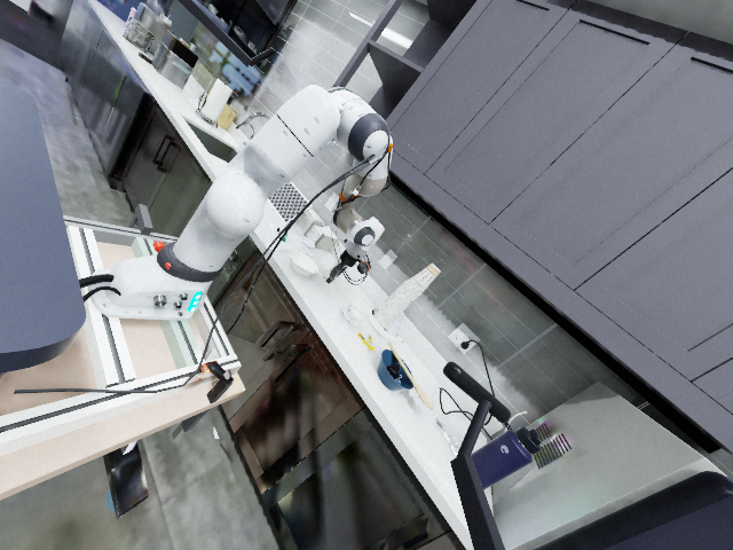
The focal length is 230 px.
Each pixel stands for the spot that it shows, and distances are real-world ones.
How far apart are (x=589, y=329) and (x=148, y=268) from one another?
129.6 centimetres

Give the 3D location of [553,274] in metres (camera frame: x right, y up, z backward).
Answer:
(0.679, 0.002, -0.821)

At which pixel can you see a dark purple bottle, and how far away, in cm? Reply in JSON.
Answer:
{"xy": [509, 457], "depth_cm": 69.6}

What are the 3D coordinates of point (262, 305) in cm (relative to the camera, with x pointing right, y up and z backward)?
(-48.1, -14.1, -105.1)

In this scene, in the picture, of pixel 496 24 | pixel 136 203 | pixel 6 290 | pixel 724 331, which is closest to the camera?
pixel 6 290

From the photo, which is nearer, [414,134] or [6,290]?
[6,290]

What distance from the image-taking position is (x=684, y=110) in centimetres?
71.2

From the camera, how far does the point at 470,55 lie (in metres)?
1.00

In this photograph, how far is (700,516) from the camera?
0.44 metres

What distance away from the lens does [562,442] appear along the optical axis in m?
0.79

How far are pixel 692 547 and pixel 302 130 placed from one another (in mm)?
1118

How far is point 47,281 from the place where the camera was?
243 mm

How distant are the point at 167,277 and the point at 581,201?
128.7 cm

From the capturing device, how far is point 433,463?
725 millimetres

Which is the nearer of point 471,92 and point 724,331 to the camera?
point 724,331

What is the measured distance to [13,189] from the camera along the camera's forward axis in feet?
0.94

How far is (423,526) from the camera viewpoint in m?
0.67

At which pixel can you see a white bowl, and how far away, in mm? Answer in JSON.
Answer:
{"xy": [304, 261], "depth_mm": 1126}

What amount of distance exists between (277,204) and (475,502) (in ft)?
5.15
